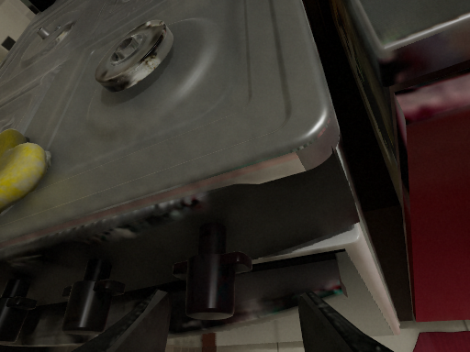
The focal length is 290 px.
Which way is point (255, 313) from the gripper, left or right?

right

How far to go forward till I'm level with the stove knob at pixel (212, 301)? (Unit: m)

0.008 m

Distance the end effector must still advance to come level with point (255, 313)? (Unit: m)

0.045 m

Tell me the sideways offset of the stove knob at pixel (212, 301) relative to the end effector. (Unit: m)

0.009 m to the left

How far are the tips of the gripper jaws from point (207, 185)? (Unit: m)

0.049 m

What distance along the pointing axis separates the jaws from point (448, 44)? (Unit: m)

0.067 m

